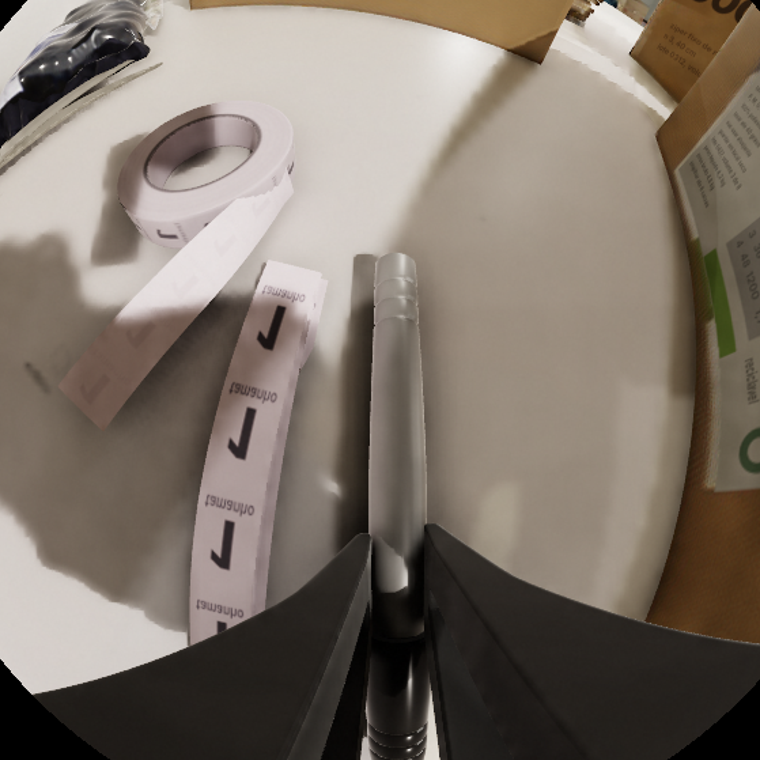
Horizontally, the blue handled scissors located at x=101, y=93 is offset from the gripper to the left.
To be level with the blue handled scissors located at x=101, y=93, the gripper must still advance 6.6 centimetres.
